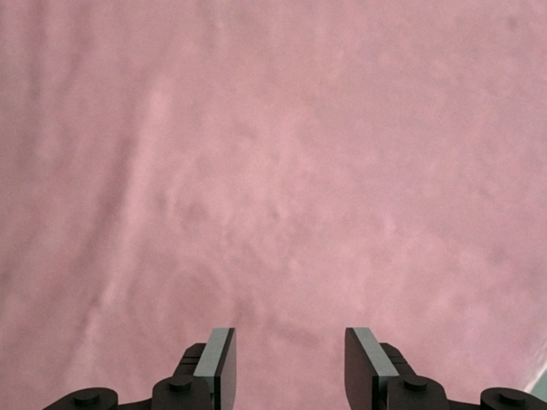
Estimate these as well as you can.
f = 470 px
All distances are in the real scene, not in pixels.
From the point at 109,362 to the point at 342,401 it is 6 inches.
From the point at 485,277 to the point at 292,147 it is 6 inches.
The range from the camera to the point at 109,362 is 12 inches.
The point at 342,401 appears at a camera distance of 12 inches.
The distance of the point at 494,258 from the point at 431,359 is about 3 inches.
